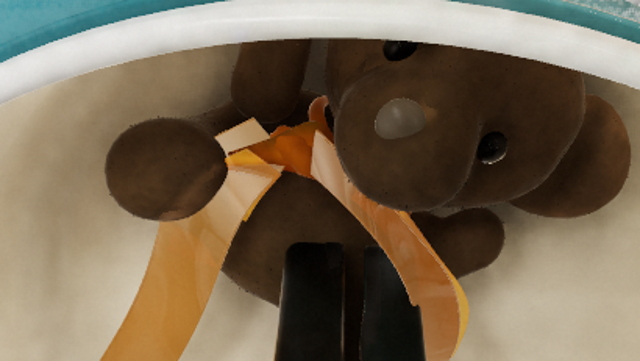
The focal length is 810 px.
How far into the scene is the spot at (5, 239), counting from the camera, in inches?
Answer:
It's roughly 4.8 inches from the lens.
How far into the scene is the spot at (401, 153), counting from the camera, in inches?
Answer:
It's roughly 3.3 inches from the lens.
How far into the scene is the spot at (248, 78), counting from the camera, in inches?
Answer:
It's roughly 3.9 inches from the lens.
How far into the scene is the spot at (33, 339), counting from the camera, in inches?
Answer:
It's roughly 5.2 inches from the lens.
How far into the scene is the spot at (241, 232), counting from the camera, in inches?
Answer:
It's roughly 4.2 inches from the lens.
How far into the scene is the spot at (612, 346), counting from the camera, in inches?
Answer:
It's roughly 5.0 inches from the lens.
